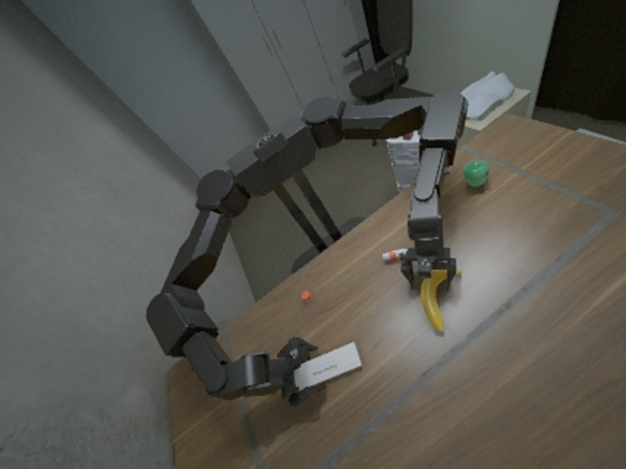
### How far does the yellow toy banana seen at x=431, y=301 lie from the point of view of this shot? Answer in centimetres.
I'd say 61.7cm.

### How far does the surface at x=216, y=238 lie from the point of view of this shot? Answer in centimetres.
I'd say 77.1cm.

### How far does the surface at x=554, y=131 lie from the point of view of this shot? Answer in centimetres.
I'd say 77.1cm.

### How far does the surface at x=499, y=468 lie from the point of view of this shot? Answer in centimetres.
I'd say 43.9cm.

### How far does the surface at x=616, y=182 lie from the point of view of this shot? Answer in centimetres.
I'd say 61.2cm.

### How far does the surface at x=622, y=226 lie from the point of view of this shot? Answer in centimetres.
I'd say 55.5cm.

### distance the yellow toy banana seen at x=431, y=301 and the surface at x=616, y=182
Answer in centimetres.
Estimated: 57.0cm.

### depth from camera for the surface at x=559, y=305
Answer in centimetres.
52.7cm, roughly.

